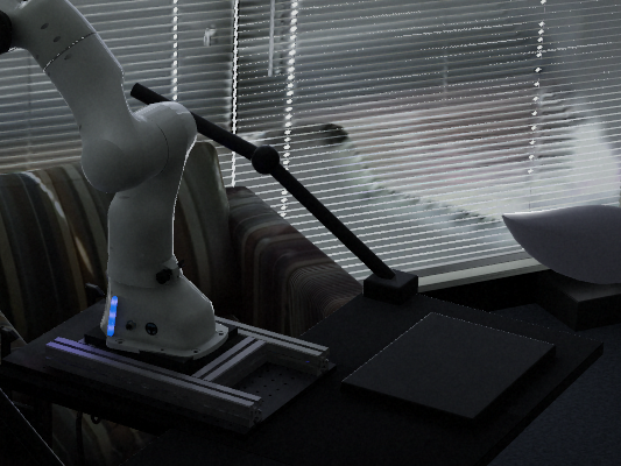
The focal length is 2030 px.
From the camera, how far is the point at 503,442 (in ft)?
10.886

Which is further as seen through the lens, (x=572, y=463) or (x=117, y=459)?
(x=572, y=463)

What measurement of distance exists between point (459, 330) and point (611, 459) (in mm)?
1262

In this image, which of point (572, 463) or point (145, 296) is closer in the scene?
point (145, 296)

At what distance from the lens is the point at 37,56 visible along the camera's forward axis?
3.355 metres

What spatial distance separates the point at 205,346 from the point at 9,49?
0.596 m

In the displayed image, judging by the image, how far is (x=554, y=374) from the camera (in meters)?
3.533

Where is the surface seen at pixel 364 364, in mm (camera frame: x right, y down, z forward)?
(93, 229, 3547)

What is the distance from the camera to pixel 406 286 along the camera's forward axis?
3783mm

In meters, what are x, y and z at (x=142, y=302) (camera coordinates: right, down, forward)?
(-0.281, 0.116, 3.409)

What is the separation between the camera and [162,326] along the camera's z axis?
340.9cm

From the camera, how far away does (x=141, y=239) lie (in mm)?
3383

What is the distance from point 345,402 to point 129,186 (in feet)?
1.687

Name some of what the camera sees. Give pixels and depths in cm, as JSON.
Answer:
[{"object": "black rectangular slab", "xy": [464, 355], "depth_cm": 353.9}]

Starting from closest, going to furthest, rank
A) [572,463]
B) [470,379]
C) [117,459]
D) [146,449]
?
[146,449], [470,379], [117,459], [572,463]

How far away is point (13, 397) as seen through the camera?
3.709m

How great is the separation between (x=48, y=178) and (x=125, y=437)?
2.201 feet

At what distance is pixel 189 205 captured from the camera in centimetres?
438.4
